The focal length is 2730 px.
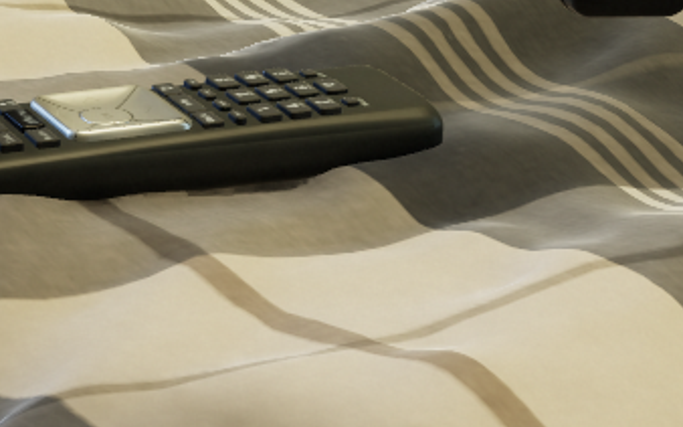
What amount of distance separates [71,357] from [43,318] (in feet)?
0.114

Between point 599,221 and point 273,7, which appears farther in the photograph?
point 273,7

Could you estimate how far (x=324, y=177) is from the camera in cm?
73.8

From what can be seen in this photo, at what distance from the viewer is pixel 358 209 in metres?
0.717

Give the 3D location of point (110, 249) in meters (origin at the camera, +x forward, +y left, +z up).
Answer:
(0.676, 0.057, -0.009)

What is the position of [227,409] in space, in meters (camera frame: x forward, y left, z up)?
(0.556, 0.023, -0.040)

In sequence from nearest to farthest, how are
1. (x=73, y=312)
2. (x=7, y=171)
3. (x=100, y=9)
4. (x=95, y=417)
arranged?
(x=95, y=417), (x=73, y=312), (x=7, y=171), (x=100, y=9)

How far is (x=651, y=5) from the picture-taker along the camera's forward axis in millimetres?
435

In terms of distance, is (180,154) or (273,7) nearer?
(180,154)

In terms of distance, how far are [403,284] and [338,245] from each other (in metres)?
0.044

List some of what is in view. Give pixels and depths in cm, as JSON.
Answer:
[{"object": "remote control", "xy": [29, 148], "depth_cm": 70.2}]

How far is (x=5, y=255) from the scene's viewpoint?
66.1 centimetres

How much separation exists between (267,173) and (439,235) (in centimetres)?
5.6

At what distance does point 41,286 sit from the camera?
2.132ft

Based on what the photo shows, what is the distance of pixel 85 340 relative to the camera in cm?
61.2

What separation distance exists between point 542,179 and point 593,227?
46mm

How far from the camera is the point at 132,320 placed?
62.6 centimetres

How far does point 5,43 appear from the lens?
2.720 ft
